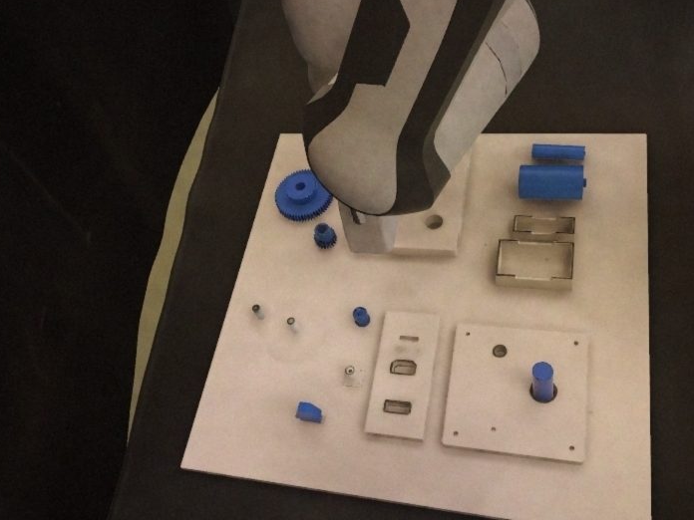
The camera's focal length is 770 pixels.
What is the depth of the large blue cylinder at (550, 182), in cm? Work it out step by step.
Real size ≈ 6.1 cm
Endpoints: (518, 182), (586, 182)
Size in the image = 586 − 518 = 68 px
Depth = focal length × real size ÷ size in the image = 770 × 6.1 ÷ 68 = 69.1 cm
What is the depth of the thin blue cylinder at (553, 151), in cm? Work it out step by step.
Real size ≈ 5.0 cm
Endpoints: (531, 150), (585, 153)
Size in the image = √((585 − 531)² + (153 − 150)²) = 54 px
Depth = focal length × real size ÷ size in the image = 770 × 5.0 ÷ 54 = 71.3 cm
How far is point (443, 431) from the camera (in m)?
0.633
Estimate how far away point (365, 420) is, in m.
0.664
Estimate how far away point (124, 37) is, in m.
1.652
